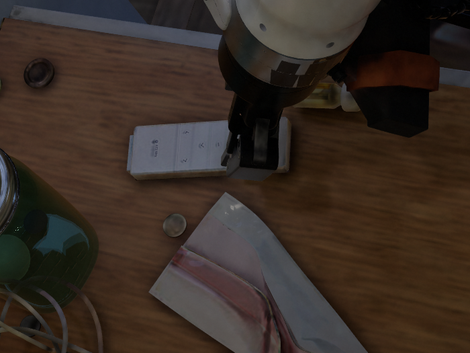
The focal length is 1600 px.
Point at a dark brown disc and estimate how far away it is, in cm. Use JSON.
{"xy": [41, 69], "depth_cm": 136.7}
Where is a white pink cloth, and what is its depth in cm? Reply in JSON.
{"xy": [230, 294], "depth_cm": 122.3}
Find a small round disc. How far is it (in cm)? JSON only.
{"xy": [176, 226], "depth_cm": 127.1}
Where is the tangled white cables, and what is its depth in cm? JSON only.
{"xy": [50, 335], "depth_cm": 119.6}
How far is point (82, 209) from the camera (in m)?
1.31
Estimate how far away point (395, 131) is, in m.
1.06
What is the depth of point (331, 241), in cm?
122.6
